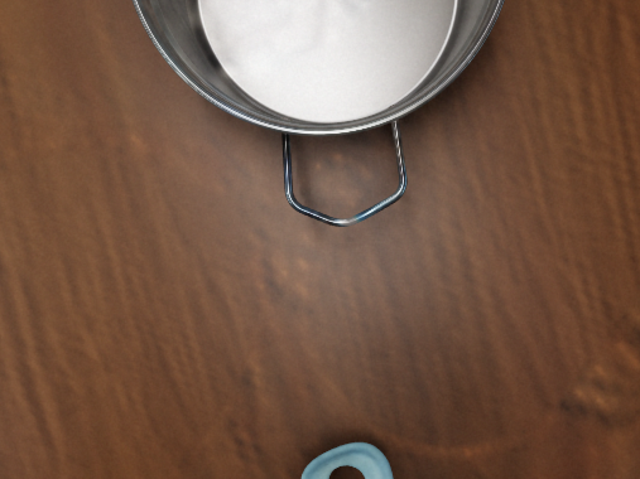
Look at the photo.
Input: What's the 3D distance the point at (x=580, y=299) to the point at (x=136, y=309)?
Output: I'd say 5.9 inches.
Input: What's the distance to the point at (x=150, y=211) from the camera position?
Output: Looks like 6.5 inches.
Input: Between the point at (x=172, y=478) and the point at (x=197, y=256), what's the distance?
Output: The distance is about 3.1 inches.
Input: I want to know how far the point at (x=136, y=309) is from the camera.
Output: It's 6.5 inches away.
Input: So how far away from us is the point at (x=172, y=478) in this picture?
Output: I'd say 6.6 inches.
Input: Between the point at (x=250, y=143) and the point at (x=529, y=426), what's the distance?
Output: It comes to 5.3 inches.
Input: Range to the point at (x=580, y=299)?
Output: 6.0 inches, roughly.
Input: At what distance from the camera does the point at (x=250, y=143) appear?
Output: About 6.3 inches.
